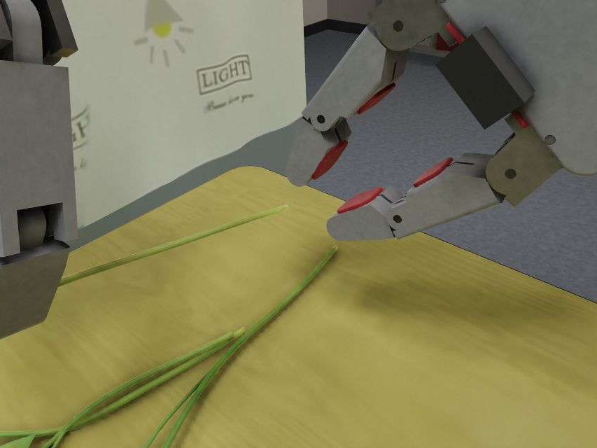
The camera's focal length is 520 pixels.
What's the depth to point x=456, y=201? Roughly 30.9cm.
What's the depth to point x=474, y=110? Roughly 25.5cm.
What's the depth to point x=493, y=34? Roughly 25.7cm.
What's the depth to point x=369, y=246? Roughly 53.9cm.
